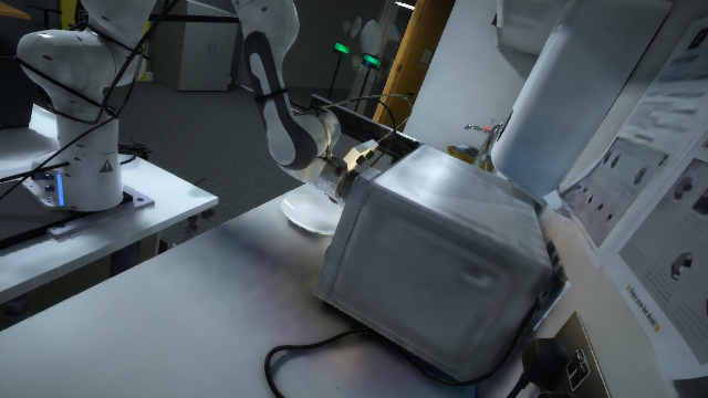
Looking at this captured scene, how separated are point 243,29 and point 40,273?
604 mm

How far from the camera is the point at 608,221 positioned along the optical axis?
404mm

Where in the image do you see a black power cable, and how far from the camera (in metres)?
(271,386), 0.438 metres

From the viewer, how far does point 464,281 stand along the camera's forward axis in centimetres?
47.3

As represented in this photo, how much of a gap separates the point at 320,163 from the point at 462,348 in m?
0.457

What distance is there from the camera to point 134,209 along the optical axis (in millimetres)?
892

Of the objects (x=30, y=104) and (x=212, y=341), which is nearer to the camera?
(x=212, y=341)

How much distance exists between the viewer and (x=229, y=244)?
2.198ft

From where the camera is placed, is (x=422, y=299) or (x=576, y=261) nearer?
(x=576, y=261)

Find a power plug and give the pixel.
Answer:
(547, 355)

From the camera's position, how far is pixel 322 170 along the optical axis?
743 mm

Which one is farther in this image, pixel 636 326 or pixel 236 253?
pixel 236 253

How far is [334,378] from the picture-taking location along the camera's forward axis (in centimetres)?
48.6

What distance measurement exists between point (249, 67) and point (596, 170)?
23.77 inches

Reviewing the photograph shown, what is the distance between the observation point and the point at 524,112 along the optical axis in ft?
2.119

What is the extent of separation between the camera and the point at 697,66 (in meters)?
0.380

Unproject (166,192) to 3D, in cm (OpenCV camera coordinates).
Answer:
(-56.8, -1.8, 102.3)

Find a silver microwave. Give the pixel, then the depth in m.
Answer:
[440, 237], 0.474 m

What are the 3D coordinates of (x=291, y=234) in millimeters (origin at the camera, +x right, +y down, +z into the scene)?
(-143, 82, 771)

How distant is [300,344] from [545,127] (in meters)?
0.579

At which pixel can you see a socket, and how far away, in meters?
(593, 381), 0.295 meters
